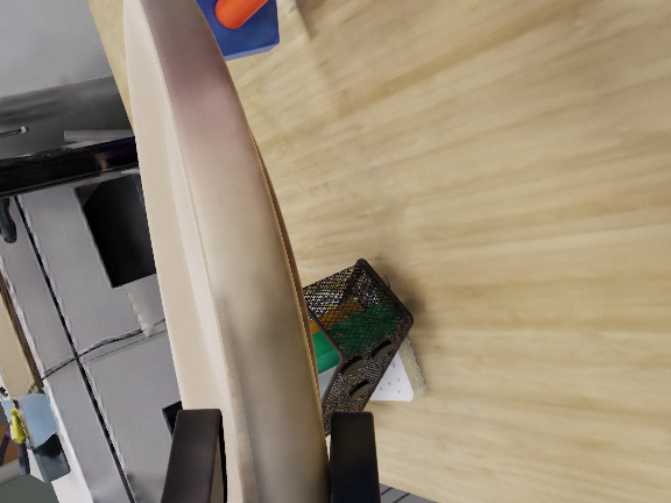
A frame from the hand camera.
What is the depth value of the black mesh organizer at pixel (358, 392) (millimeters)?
About 495 mm.
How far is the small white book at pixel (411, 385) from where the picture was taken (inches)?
About 19.1 in.
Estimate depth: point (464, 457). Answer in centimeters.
About 48.6 cm.
